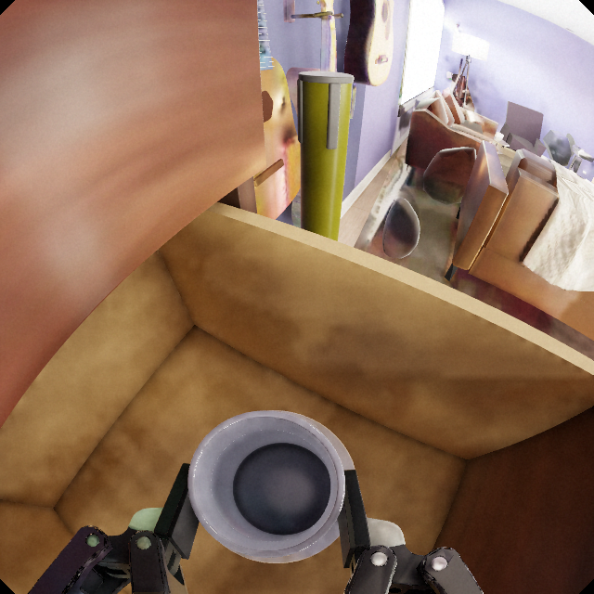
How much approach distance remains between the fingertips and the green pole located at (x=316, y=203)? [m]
0.322 metres
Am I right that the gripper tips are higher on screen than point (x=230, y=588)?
yes
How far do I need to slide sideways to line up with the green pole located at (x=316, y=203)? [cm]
right: 4.0 centimetres
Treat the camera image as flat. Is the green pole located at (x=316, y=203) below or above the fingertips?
above
